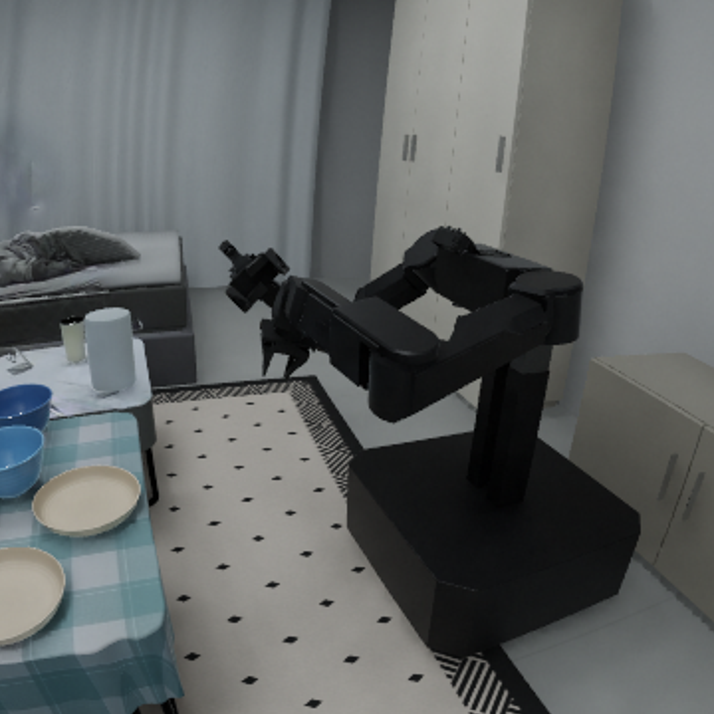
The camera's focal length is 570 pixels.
Need the closer of the beige plate at column 12, row 578 and the point at column 90, row 254 to the camera. The beige plate at column 12, row 578.
Which is at less depth: the point at column 546, row 252 or the light grey canister at column 104, row 373? The light grey canister at column 104, row 373.
Pick the nearer of the point at column 675, row 409 and the point at column 356, row 389. The point at column 675, row 409.
Depth of the point at column 619, row 330 from the viewer? ~208 cm.
Estimate the camera's range to the point at column 203, row 552. ~146 cm.
What depth would a depth sensor at the camera report for the point at column 615, row 185? ~204 cm.
